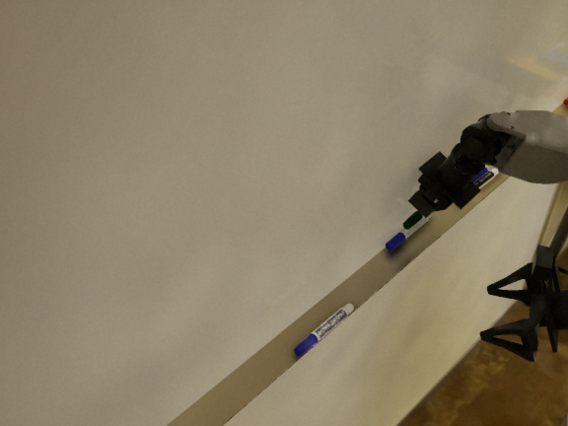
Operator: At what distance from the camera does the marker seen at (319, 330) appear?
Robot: 51.1 in
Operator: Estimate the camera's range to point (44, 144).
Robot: 30.2 in
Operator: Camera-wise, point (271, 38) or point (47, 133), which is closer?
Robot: point (47, 133)
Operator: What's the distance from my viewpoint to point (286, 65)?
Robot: 39.3 in
